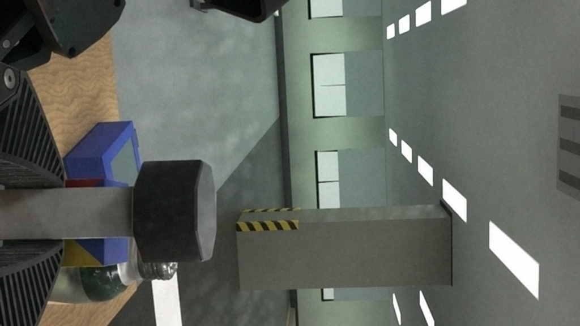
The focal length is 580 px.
Query: Give me the range from the camera to the surface at (102, 80). Measure in centimetres. Reply in plain English.
Result: Close to 62.4 centimetres.
Query: What is the distance between the camera and the surface at (127, 133), in centimetres? Reply in plain English.
Result: It's about 58.5 centimetres away.
Query: The surface at (139, 277) or the surface at (174, 224), which one's closer? Reply in plain English.
Result: Looks like the surface at (174, 224).
Query: How far into the scene is the surface at (204, 165), counting from the camera, in centimetres? Reply in plain English.
Result: The depth is 18.3 centimetres.
Query: Judging from the image, how far is the dark grey knob seen at (179, 217) from the surface at (112, 86), in centimetres? Reply in plain English.
Result: The distance is about 51.8 centimetres.
Query: distance from camera to the dark grey knob seen at (179, 217), in centimetres? Reply in plain English.
Result: Roughly 17.1 centimetres from the viewpoint.
Query: please estimate depth for the surface at (112, 86)
Measure in centimetres. Reply in plain English.
Result: I'd estimate 65.1 centimetres.
